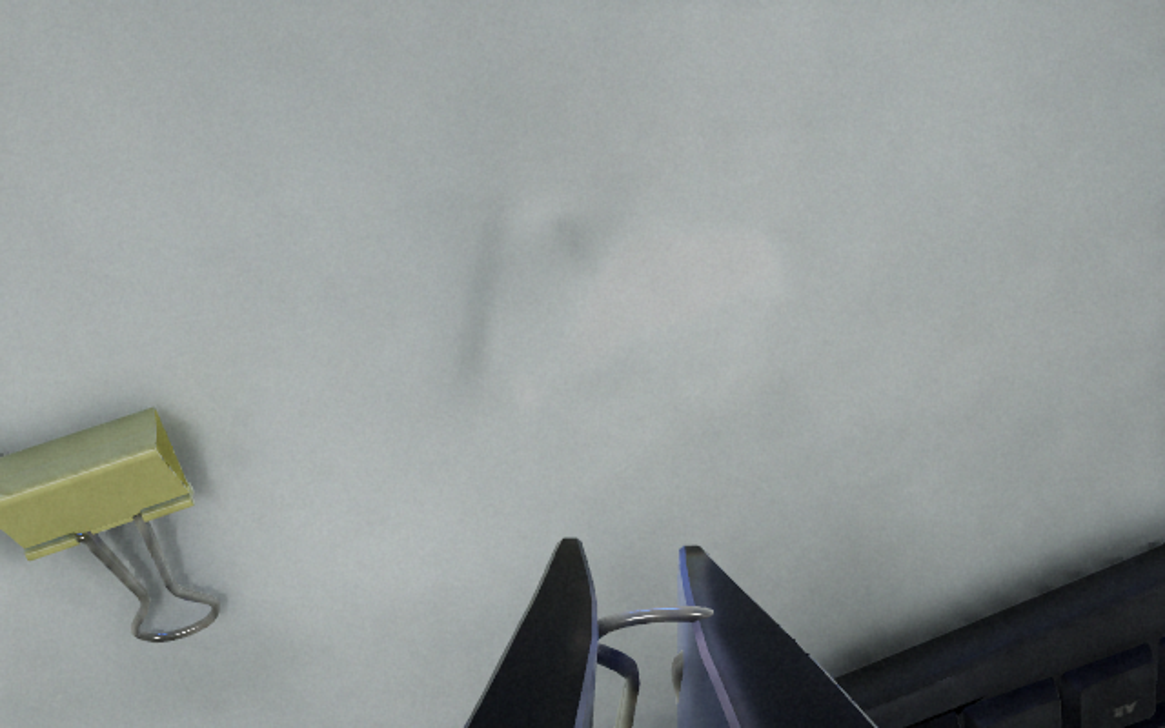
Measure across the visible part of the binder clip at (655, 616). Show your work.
Actual size ~ 1.1 cm
Opposite edges: (597, 627), (707, 608)
Size in the image = sqrt((707 - 597)**2 + (627 - 608)**2) = 112 px
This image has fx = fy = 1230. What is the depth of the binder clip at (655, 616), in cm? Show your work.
Distance = focal length * actual size / size in the image = 1230 * 1.1 / 112 = 12.1 cm
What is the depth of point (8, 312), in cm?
16.9
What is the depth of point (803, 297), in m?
0.208
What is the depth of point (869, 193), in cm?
20.1
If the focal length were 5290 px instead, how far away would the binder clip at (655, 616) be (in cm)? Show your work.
Distance = focal length * actual size / size in the image = 5290 * 1.1 / 112 = 52.0 cm
